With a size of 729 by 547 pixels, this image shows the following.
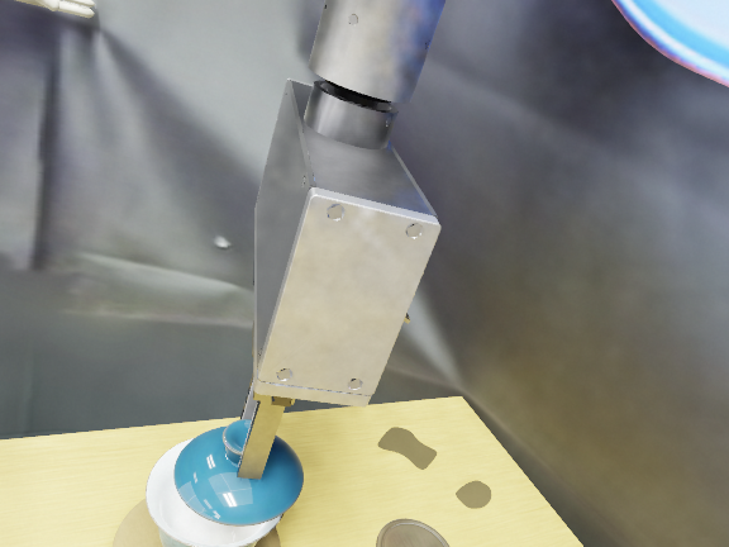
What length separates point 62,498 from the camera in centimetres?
37.1

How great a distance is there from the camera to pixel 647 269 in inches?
13.48

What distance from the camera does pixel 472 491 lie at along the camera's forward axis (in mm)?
483

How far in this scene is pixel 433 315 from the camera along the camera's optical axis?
23.44 inches

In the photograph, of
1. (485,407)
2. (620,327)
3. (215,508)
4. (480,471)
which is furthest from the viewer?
(485,407)

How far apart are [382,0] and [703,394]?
11.49 inches

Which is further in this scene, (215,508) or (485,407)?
(485,407)

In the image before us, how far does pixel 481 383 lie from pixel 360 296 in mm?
420

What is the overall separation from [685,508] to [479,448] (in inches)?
6.88

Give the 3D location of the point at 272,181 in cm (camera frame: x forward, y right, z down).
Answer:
(27.4, -4.3, -4.3)

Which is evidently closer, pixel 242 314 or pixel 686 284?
pixel 686 284

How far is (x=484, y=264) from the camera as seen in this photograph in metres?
0.494

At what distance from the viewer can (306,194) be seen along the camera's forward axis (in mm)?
177

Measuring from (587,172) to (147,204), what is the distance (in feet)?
1.815

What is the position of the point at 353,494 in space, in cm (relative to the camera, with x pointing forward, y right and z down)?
(44.3, -0.8, 16.8)

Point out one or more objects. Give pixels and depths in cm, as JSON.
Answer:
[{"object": "teal teacup lid", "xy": [208, 498], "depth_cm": 30.3}]

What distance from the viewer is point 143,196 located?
2.383ft

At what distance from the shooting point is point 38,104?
63.5cm
